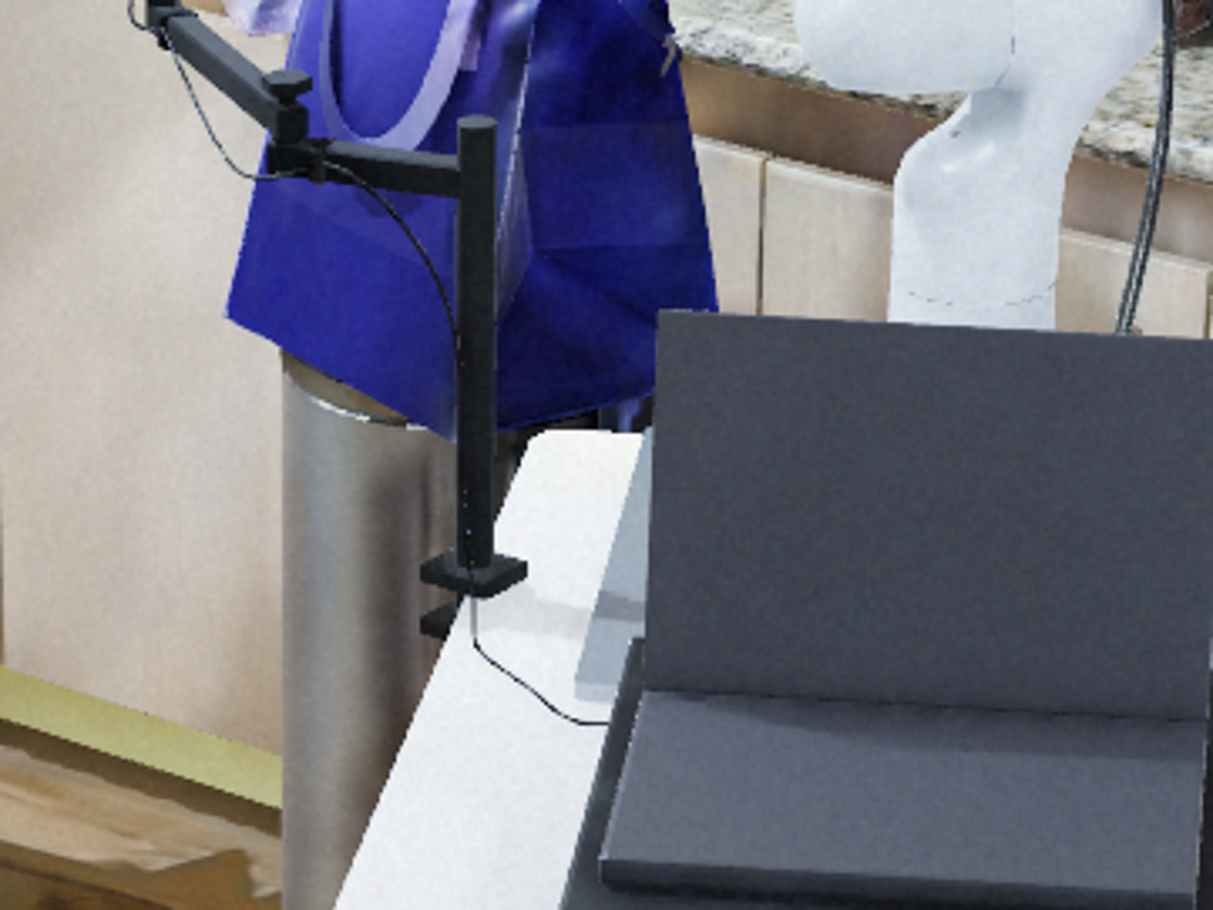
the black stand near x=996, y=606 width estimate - 0.34 m
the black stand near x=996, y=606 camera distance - 3.97 m
